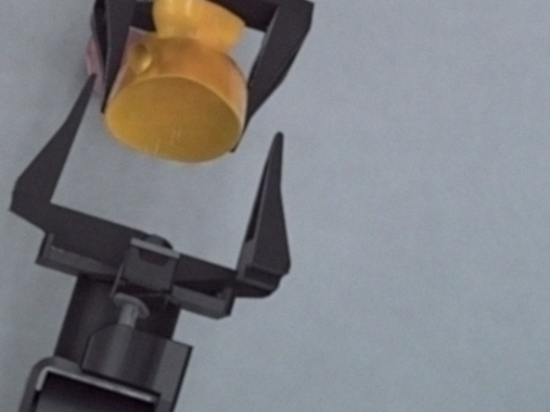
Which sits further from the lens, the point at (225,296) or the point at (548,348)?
The point at (548,348)
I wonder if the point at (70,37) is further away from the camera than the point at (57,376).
Yes
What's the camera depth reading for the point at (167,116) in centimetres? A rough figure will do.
110 centimetres
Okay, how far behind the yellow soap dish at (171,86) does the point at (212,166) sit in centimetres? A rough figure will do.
17 centimetres
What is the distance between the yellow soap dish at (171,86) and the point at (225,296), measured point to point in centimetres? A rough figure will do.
15 centimetres
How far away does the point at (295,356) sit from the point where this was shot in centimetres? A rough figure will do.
122 centimetres
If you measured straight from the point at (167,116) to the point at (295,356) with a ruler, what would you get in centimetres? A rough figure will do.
20 centimetres
